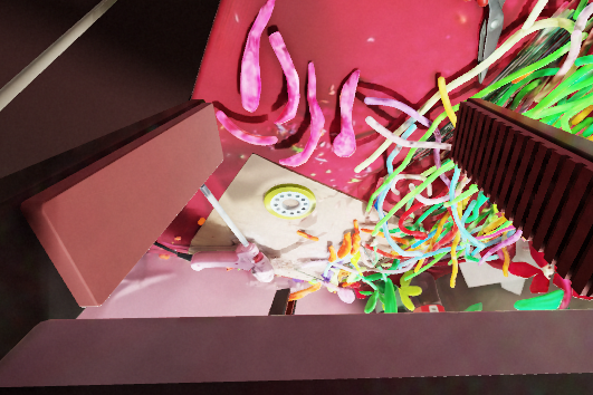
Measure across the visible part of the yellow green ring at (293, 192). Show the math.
Real size ≈ 6.6 cm
Edge pixels: (263, 201), (315, 201)
Apparent size = 315 - 263 = 52 px
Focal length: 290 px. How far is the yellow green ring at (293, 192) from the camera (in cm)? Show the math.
Depth = focal length * real size / apparent size = 290 * 6.6 / 52 = 36.8 cm
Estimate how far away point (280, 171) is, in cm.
34.1
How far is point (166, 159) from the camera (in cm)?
7.3
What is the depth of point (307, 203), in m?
0.381
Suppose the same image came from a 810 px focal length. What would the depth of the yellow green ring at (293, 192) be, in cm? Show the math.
Depth = focal length * real size / apparent size = 810 * 6.6 / 52 = 102.8 cm
